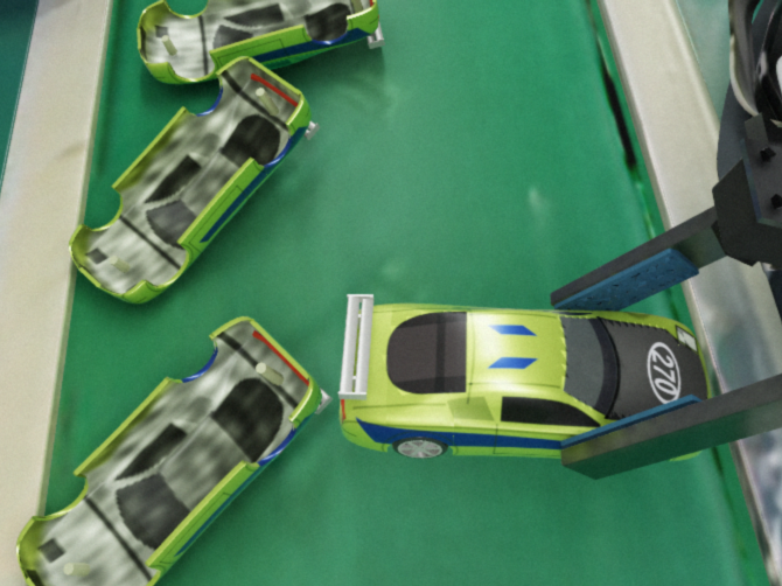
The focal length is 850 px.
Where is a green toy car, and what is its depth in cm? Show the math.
Pixel: (601, 357)
Edge pixels: (521, 456), (531, 309)
Apparent size = sqrt((531 - 521)^2 + (456 - 309)^2) = 147 px
Real size: about 5.3 cm
Depth = focal length * real size / apparent size = 850 * 5.3 / 147 = 30.6 cm
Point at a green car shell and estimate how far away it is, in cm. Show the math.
Pixel: (118, 552)
Edge pixels: (115, 430), (211, 522)
Apparent size = sqrt((211 - 115)^2 + (522 - 430)^2) = 133 px
Real size: about 5.6 cm
Depth = focal length * real size / apparent size = 850 * 5.6 / 133 = 35.8 cm
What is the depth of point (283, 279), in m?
0.434
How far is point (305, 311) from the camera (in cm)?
42.5
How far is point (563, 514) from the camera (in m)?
0.371
